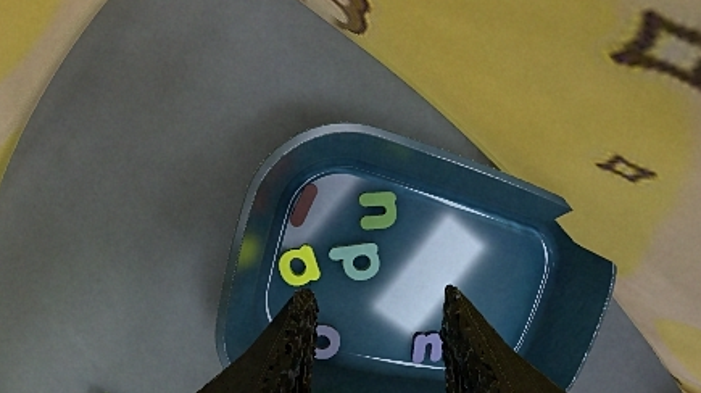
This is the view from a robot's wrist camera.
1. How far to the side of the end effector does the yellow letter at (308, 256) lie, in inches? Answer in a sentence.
To be in line with the yellow letter at (308, 256), the fingertips should slide 1.7 inches left.
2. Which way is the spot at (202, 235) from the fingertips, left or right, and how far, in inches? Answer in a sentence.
To line the gripper up with the spot at (202, 235), it needs to move 4.6 inches left.
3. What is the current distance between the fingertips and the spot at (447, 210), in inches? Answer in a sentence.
The gap between the jaw tips and the spot at (447, 210) is about 5.8 inches.
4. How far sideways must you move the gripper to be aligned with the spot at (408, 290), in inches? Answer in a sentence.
To line the gripper up with the spot at (408, 290), it needs to move 0.9 inches right.
